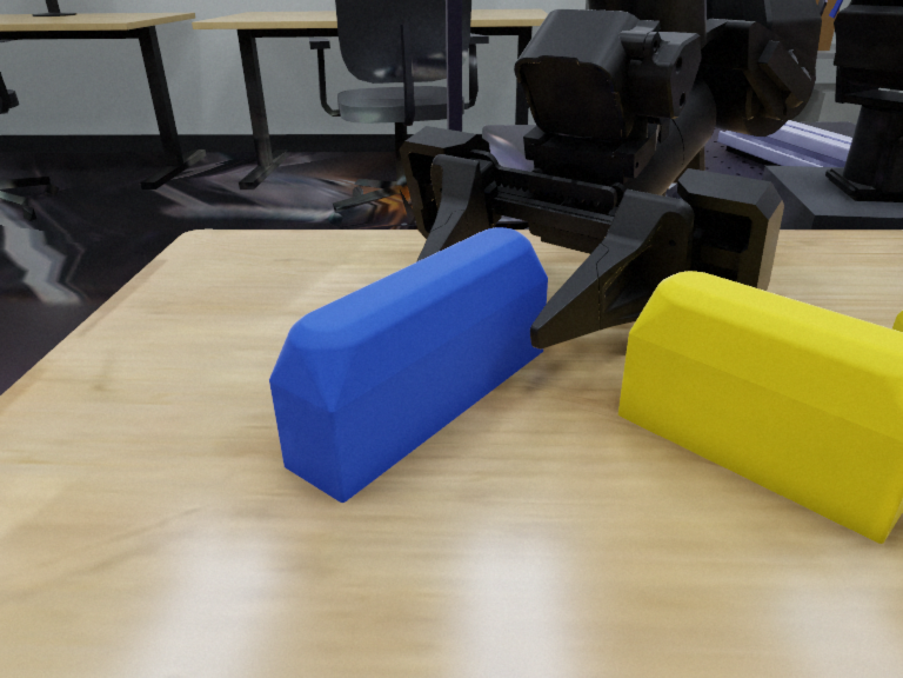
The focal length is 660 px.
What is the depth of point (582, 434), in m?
0.254
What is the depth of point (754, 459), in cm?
22.6
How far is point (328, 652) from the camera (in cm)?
17.4
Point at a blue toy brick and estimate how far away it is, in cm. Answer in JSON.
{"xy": [420, 373], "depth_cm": 23.6}
